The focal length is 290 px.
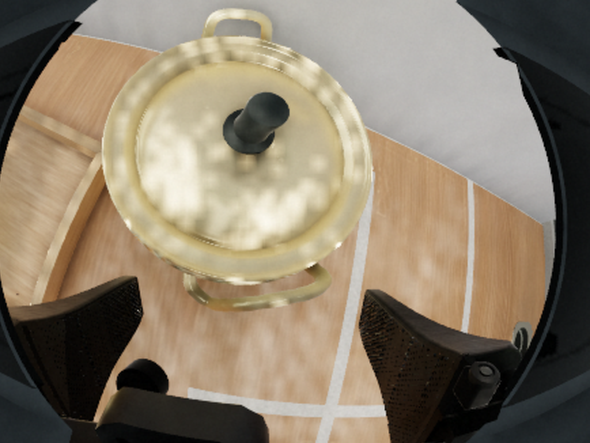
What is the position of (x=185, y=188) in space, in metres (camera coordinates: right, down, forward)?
(-0.056, -0.017, 0.142)

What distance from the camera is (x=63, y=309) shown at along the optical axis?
67mm

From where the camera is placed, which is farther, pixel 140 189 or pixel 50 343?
pixel 140 189

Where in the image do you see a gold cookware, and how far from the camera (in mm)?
[204,114], 151 mm

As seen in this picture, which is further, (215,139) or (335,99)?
(335,99)

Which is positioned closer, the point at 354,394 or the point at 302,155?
the point at 302,155

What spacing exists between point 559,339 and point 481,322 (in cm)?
37.4

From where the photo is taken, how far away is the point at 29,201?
158 mm

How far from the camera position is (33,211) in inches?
6.23

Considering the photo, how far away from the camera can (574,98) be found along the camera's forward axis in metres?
0.011

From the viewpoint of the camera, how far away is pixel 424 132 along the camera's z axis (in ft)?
0.907

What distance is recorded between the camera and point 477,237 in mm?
318

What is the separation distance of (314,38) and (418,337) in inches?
8.59

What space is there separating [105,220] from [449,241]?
1.101ft

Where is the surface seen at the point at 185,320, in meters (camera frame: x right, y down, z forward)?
(-0.079, 0.071, 0.192)

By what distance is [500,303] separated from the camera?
1.028ft

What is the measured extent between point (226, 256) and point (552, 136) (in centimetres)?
14.3

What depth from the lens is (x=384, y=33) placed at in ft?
0.585
